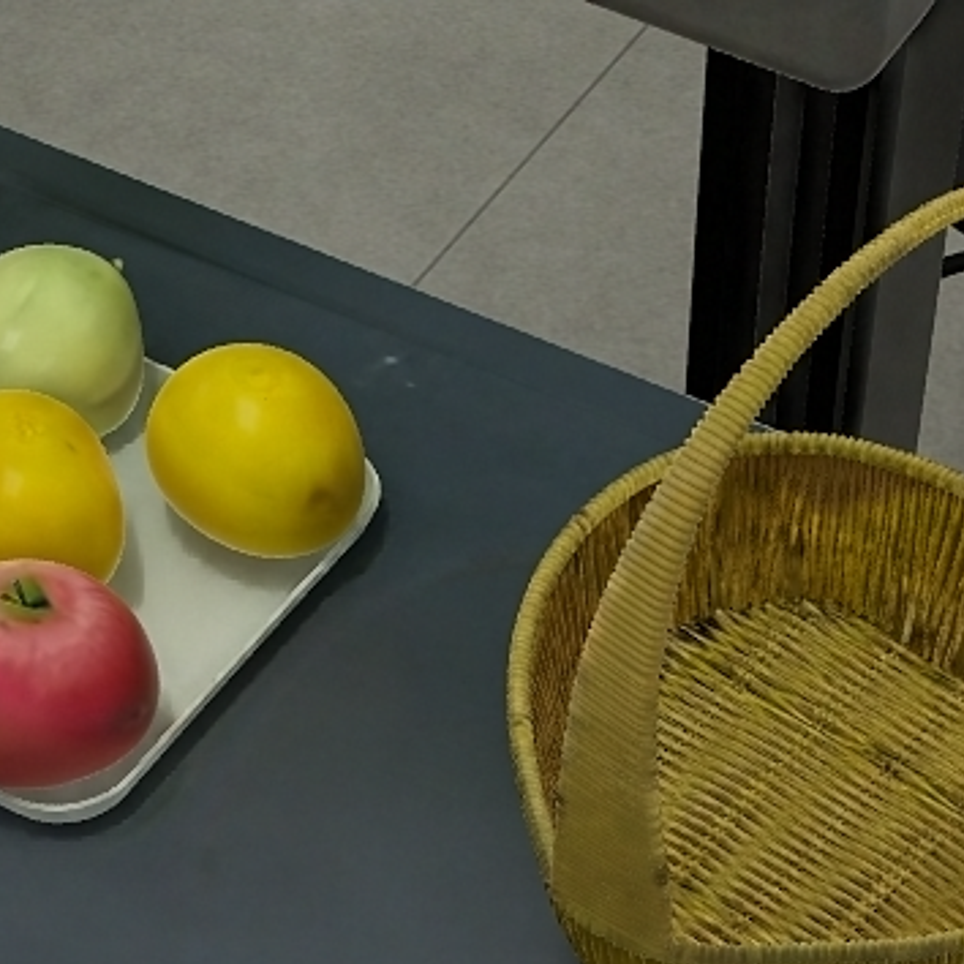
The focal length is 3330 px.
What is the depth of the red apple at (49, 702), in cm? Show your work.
Real size ≈ 8.2 cm
Edges: (49, 561), (49, 789)
Size in the image = 789 - 561 = 228 px
Distance from the camera = focal length · real size / size in the image = 3330 · 8.2 / 228 = 119.8 cm
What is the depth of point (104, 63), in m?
2.67
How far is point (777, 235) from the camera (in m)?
1.63
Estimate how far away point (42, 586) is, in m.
1.19
